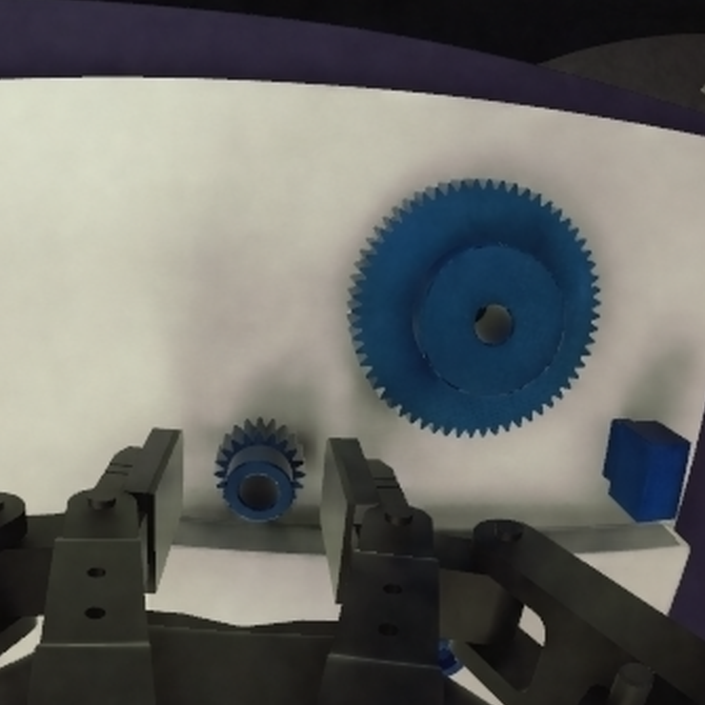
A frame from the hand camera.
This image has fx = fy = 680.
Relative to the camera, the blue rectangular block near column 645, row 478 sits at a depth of 156 mm.
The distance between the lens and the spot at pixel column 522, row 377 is 151 mm.
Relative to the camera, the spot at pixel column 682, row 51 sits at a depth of 988 mm.
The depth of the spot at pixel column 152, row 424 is 165 mm.
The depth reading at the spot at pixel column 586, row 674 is 86 mm.
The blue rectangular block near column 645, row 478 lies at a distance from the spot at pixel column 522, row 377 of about 42 mm.
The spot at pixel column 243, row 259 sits 158 mm from the camera.
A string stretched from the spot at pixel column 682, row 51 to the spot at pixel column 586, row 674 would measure 1182 mm.
